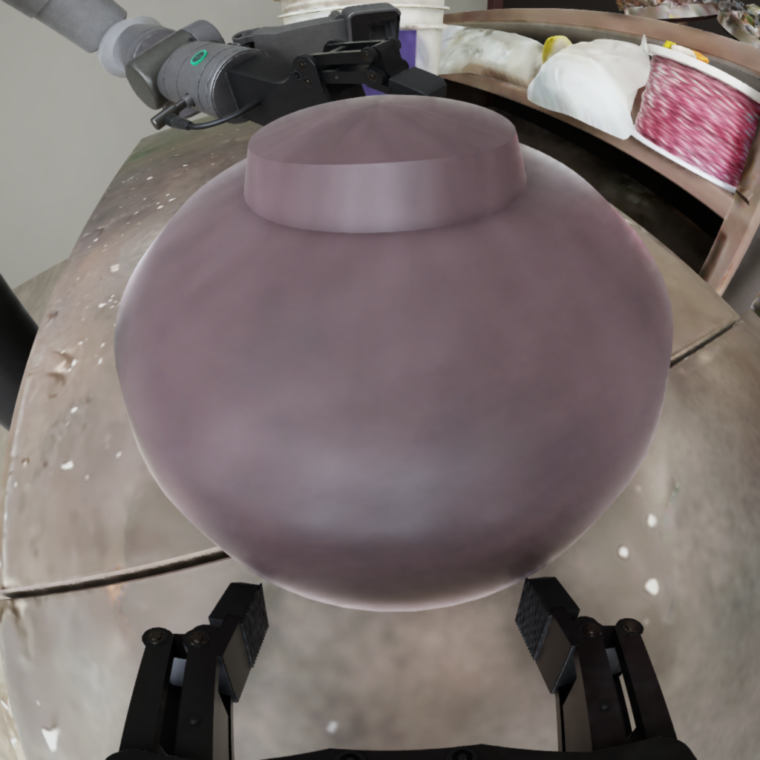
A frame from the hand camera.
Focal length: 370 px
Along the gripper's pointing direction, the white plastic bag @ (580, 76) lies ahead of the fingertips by 0.131 m.
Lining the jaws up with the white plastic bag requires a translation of 0.153 m to the right and 0.288 m up.
